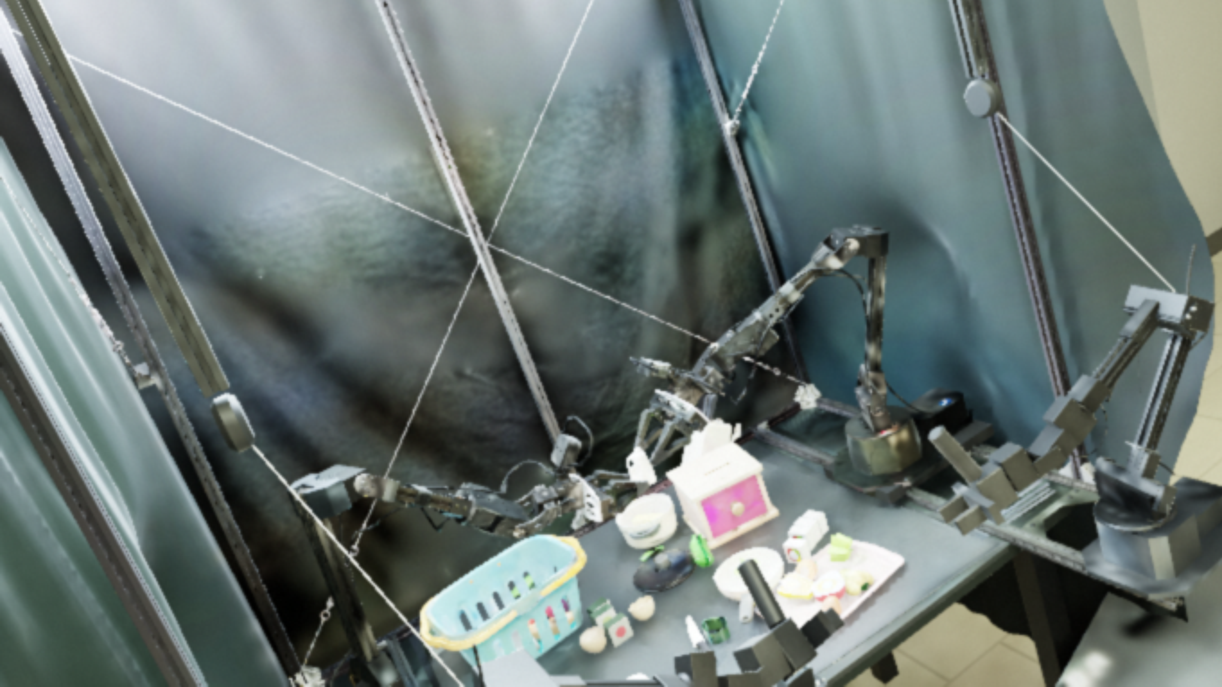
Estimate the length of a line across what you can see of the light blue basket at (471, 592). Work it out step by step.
Real span ≈ 24.5 cm
Edge pixels: (448, 649), (584, 564)
Span in pixels = sqrt((584 - 448)^2 + (649 - 564)^2) = 160 px
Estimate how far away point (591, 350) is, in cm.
182.9
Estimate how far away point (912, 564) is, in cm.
139.2
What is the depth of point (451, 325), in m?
1.676
